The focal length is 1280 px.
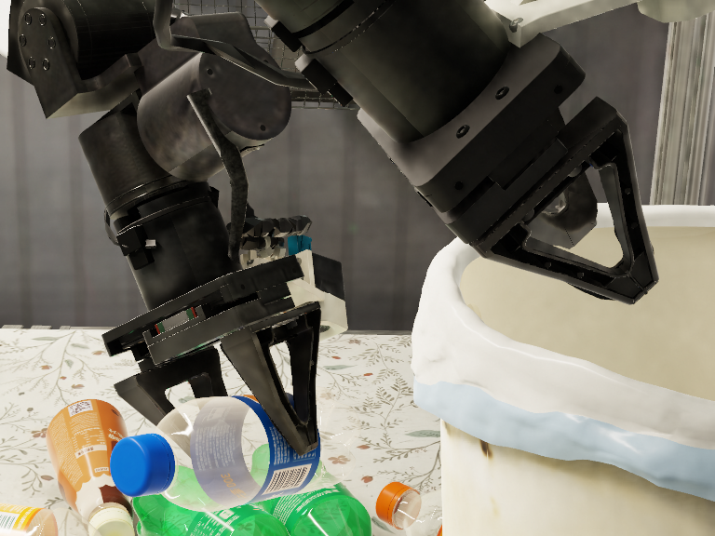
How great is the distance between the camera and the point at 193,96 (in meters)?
0.615

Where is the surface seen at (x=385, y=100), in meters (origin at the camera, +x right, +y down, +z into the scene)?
(0.010, -0.057, 0.437)

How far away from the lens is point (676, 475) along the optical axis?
1.308ft

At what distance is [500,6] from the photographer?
18.02 inches

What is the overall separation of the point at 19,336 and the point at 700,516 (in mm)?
973

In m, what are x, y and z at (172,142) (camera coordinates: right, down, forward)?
(-0.093, -0.063, 0.646)

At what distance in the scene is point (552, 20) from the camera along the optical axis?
433 millimetres

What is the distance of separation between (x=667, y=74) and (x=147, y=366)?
0.768 metres

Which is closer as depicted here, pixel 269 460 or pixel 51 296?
pixel 269 460

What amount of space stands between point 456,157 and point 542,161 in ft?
0.097

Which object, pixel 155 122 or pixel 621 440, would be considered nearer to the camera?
pixel 621 440

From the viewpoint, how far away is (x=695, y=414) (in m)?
0.399

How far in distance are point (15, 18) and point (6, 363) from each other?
57.3 cm

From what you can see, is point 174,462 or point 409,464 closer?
point 174,462

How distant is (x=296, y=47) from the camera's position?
435 millimetres

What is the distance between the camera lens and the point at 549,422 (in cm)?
42.9

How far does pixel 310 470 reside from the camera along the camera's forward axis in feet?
2.283
